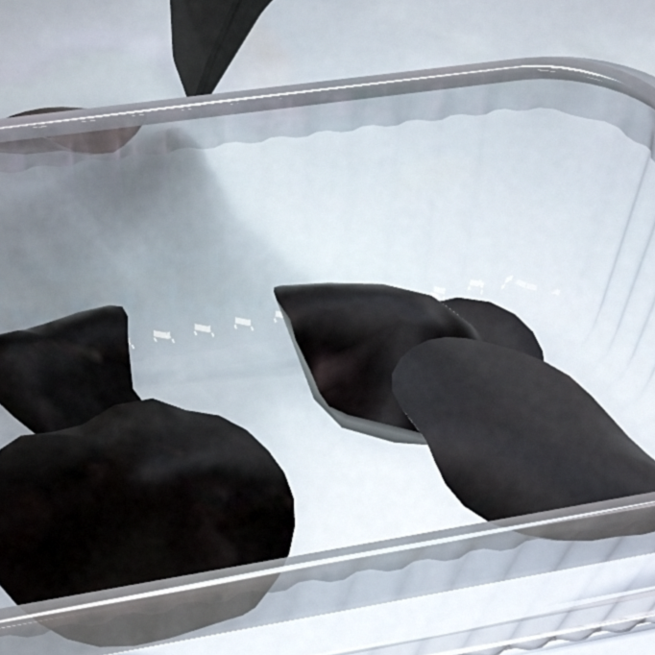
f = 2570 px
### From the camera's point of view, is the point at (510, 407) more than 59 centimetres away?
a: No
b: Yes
a: No

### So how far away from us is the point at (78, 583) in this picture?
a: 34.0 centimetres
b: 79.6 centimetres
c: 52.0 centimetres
a: 34.0 centimetres

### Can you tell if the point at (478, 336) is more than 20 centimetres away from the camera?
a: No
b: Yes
b: Yes

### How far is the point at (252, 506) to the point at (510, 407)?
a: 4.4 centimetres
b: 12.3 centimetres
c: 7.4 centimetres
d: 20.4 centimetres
a: 4.4 centimetres

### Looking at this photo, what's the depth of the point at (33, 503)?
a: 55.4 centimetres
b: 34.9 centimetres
b: 34.9 centimetres

